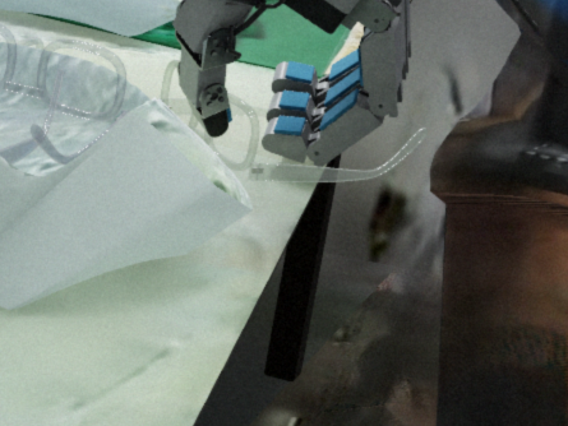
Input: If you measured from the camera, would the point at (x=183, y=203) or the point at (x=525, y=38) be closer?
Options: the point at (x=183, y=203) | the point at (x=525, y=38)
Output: the point at (x=183, y=203)
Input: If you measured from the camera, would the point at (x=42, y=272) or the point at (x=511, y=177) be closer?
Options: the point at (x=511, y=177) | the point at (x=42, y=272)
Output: the point at (x=42, y=272)
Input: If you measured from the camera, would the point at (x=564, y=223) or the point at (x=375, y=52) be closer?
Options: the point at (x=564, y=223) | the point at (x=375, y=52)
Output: the point at (x=375, y=52)
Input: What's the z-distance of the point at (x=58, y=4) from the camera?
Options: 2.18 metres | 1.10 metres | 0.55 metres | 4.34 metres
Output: 2.18 metres
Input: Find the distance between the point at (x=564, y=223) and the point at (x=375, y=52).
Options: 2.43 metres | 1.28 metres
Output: 1.28 metres
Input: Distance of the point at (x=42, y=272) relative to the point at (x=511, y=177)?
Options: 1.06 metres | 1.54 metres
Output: 1.54 metres
